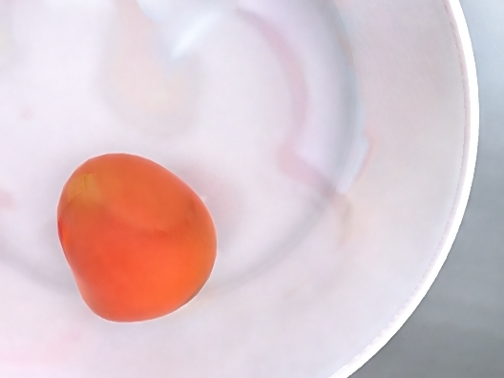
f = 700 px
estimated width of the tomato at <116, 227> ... 5.0 centimetres
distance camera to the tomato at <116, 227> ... 21.2 centimetres
